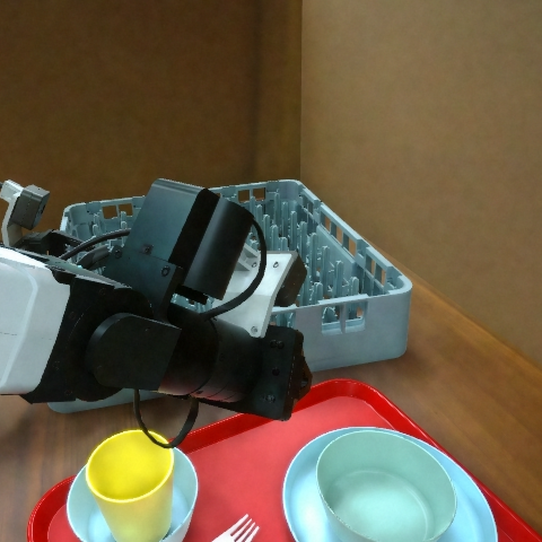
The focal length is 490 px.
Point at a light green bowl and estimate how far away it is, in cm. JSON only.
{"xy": [385, 494], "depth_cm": 47.7}
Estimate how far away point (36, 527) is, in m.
0.462
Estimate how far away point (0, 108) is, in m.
1.004
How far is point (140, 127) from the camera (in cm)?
110.0
